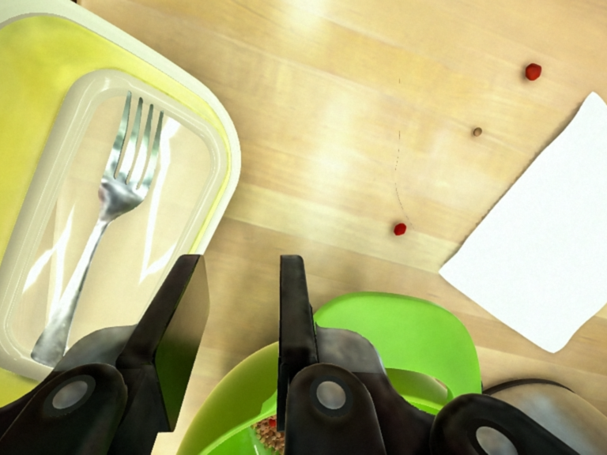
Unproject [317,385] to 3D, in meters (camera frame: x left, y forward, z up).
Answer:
(-0.002, 0.038, -0.022)

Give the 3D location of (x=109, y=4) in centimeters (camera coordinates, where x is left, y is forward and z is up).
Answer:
(10.8, 13.3, 12.3)

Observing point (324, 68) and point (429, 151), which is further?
point (429, 151)

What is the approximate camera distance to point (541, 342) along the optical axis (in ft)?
0.82

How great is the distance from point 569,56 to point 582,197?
10.0cm

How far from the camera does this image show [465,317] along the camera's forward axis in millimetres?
233

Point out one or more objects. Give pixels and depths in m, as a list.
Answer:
- white napkin (536,288): 0.236 m
- steel fork (118,193): 0.153 m

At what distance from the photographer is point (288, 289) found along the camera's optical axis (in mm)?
61

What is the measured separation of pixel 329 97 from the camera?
16.9 centimetres

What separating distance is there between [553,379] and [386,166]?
0.26 metres

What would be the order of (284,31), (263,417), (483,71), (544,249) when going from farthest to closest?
1. (544,249)
2. (483,71)
3. (284,31)
4. (263,417)

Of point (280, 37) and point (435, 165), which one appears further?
point (435, 165)

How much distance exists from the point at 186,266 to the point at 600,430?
322 millimetres

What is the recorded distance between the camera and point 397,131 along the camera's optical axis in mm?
183

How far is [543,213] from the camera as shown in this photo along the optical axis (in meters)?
0.22

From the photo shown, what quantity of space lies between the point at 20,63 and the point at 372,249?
0.22 metres

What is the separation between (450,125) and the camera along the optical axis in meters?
0.19

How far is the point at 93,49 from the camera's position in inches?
4.43
